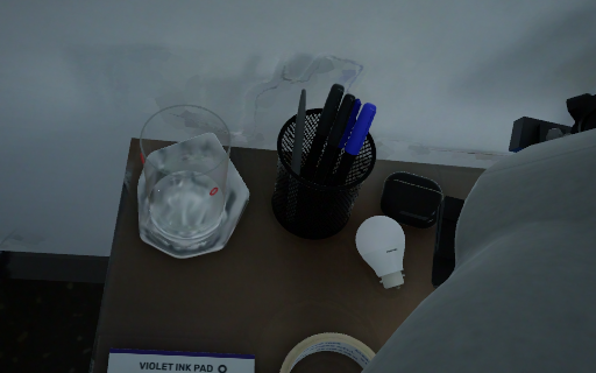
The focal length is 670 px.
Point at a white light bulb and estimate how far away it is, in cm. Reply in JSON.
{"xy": [387, 246], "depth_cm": 60.2}
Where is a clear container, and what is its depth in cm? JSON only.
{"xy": [191, 199], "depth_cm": 54.3}
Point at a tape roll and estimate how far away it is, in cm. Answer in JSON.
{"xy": [321, 343], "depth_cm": 56.4}
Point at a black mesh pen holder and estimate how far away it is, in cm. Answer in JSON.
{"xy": [332, 229], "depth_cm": 63.4}
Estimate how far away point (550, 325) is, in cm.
16.8
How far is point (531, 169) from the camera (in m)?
0.281
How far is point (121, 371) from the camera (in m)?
0.536
